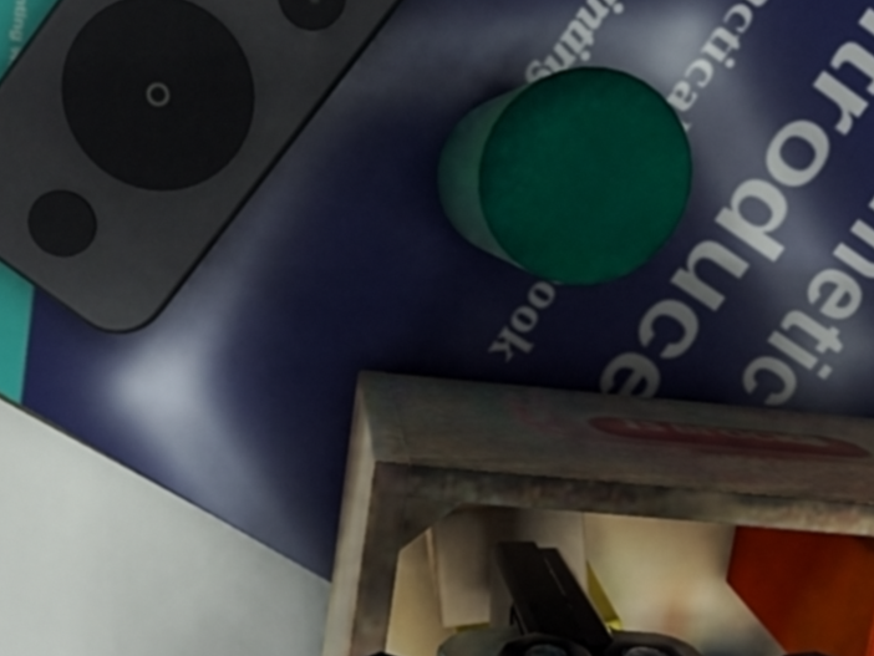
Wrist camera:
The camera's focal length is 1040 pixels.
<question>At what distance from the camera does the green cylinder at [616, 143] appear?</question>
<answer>144 millimetres</answer>
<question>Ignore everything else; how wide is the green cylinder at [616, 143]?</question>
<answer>30 millimetres</answer>
